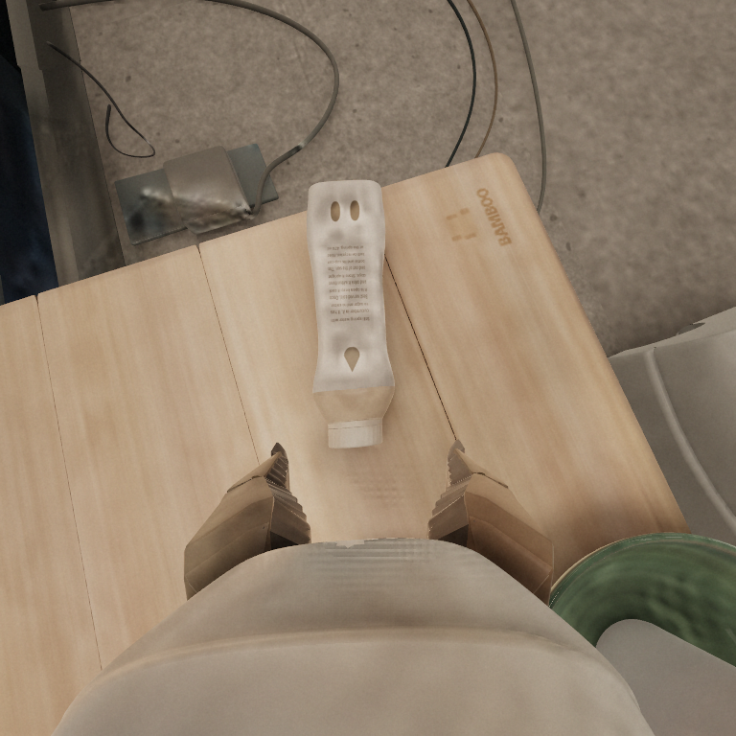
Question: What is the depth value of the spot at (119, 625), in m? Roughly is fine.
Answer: 0.25

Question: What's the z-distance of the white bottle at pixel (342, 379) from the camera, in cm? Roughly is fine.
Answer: 22

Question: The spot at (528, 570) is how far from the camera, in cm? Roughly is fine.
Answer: 9

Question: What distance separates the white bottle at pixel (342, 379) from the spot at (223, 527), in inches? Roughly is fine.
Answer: 5

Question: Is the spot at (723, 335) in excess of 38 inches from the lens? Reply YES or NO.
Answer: NO

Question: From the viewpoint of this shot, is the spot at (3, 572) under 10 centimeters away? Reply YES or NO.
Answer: NO

